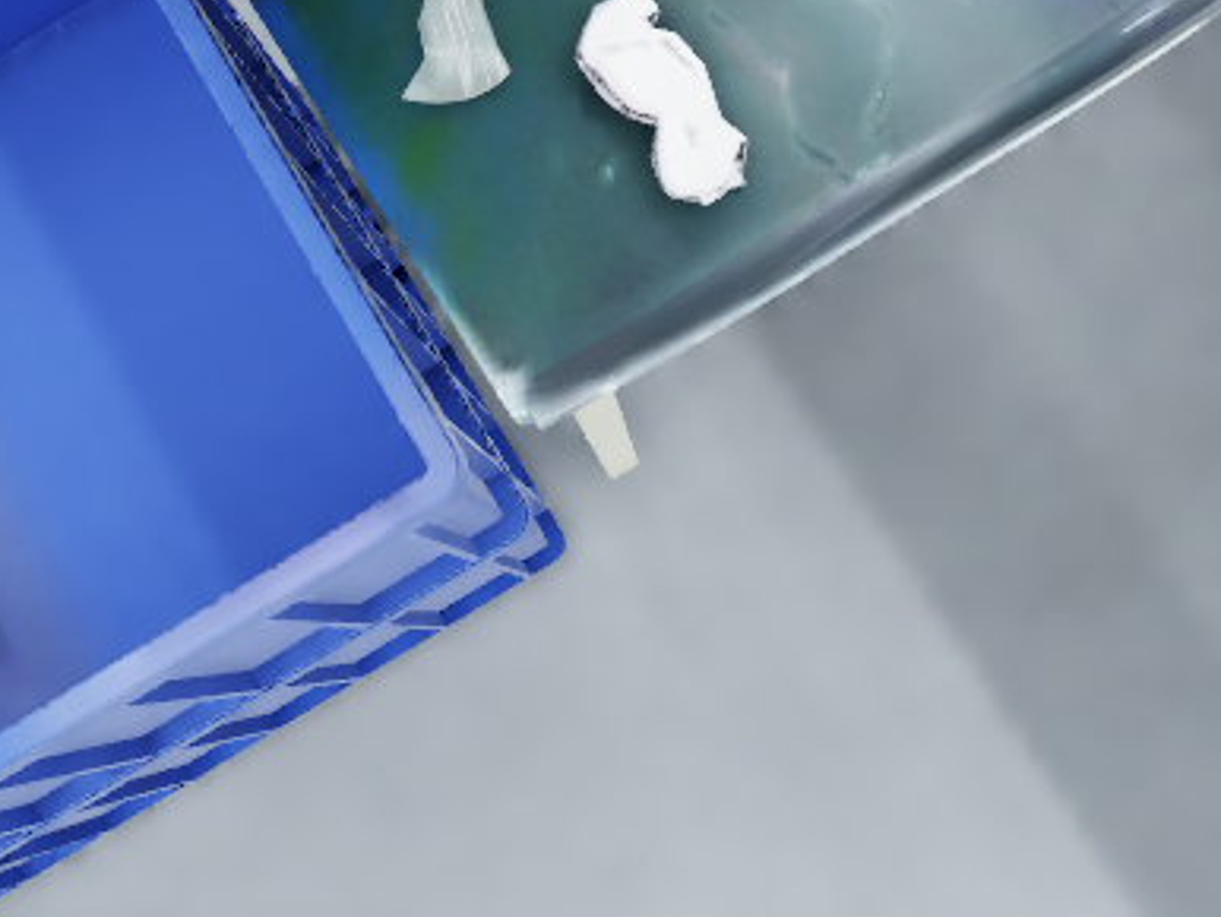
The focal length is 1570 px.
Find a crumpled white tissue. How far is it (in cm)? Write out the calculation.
Location: (631, 39)
Opposite edges: (599, 3), (727, 191)
Size in pixels = √((727 − 599)² + (191 − 3)²) = 227 px
True size ≈ 11.3 cm
Distance from the camera = focal length × true size / size in pixels = 1570 × 11.3 / 227 = 78.2 cm
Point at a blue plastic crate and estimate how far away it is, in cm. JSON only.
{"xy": [510, 567], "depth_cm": 129.6}
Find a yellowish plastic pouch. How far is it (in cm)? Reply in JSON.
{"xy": [463, 42], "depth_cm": 76.1}
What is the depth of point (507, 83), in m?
0.77
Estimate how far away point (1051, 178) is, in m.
1.47
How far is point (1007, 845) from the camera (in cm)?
137.1
